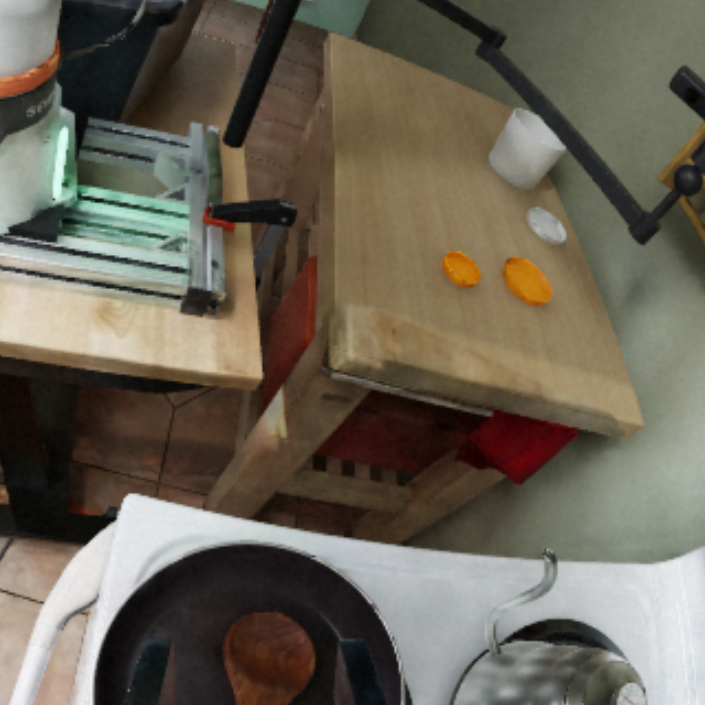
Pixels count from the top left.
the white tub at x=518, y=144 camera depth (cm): 99
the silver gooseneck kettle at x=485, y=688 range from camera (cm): 38
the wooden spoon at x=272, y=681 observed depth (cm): 33
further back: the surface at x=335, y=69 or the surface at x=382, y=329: surface at x=335, y=69
